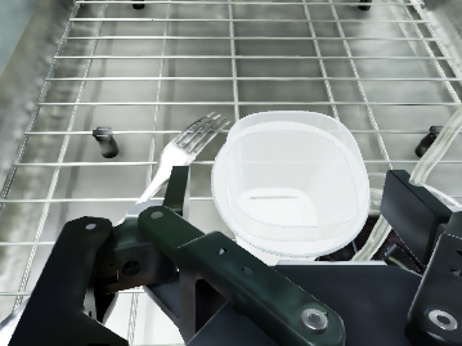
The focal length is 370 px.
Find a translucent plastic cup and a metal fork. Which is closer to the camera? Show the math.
Translucent plastic cup: at (305, 147), depth ≈ 20.5 cm
Metal fork: at (165, 162), depth ≈ 23.3 cm
Comparison: 20.5 < 23.3
Closer: translucent plastic cup
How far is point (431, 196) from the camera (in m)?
0.14
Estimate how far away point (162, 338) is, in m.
0.20
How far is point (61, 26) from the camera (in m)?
0.35
